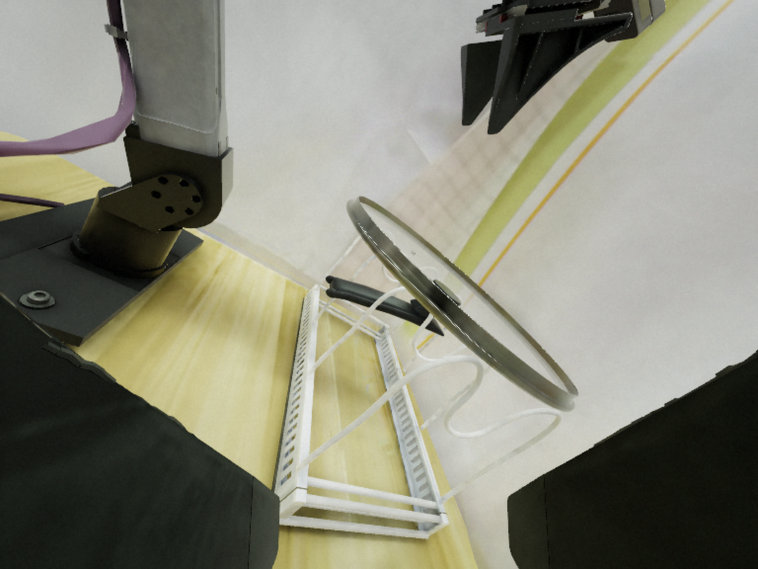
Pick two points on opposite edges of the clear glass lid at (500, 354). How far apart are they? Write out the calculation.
Actual span ≈ 18.2 cm
Opposite edges: (373, 252), (571, 411)
Span in the image = √((571 − 373)² + (411 − 252)²) = 254 px
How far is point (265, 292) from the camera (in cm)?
39.3
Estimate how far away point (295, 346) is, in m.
0.35
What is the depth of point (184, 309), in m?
0.27
